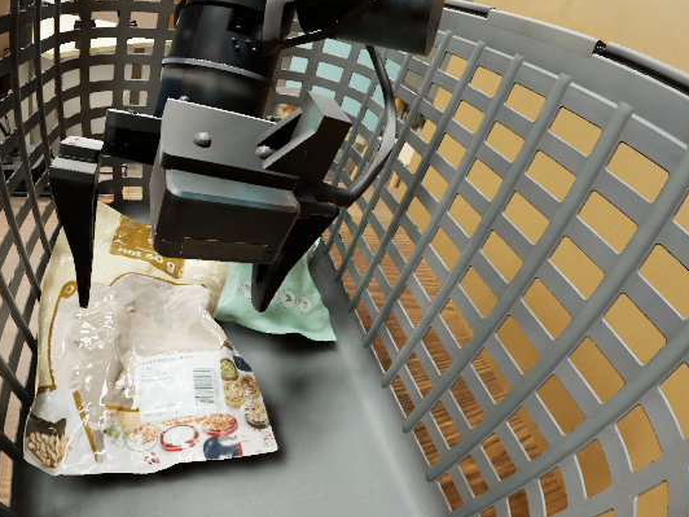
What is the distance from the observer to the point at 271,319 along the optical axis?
0.892ft

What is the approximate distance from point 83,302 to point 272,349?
13.9cm

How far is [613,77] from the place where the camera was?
0.394ft

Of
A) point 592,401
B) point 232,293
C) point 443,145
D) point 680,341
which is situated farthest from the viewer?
point 443,145

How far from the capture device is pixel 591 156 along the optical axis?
0.131m

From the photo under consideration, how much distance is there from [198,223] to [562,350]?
140 mm

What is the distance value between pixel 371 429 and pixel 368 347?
60 mm

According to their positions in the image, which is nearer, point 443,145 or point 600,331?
point 600,331

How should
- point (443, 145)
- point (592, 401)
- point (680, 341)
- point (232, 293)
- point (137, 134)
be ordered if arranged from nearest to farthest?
point (680, 341)
point (592, 401)
point (137, 134)
point (232, 293)
point (443, 145)

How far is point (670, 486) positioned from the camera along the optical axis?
0.073 metres

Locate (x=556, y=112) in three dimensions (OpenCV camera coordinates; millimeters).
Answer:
(94, -65, 147)

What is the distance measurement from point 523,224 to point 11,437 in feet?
1.420

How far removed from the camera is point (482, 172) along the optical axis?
0.373 metres

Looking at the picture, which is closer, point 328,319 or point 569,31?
point 569,31

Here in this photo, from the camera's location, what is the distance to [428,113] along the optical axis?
0.770 ft

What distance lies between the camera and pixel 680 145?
96mm

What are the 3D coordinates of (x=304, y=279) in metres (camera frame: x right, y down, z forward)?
(-0.031, 0.016, 0.302)

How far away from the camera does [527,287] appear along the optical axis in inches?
6.22

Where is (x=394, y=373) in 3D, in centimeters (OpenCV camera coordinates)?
(3.1, 7.4, 24.3)

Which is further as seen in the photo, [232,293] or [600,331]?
[232,293]

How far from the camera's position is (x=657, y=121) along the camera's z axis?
10.4cm

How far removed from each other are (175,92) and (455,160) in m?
0.333

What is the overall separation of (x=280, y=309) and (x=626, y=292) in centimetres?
21.9
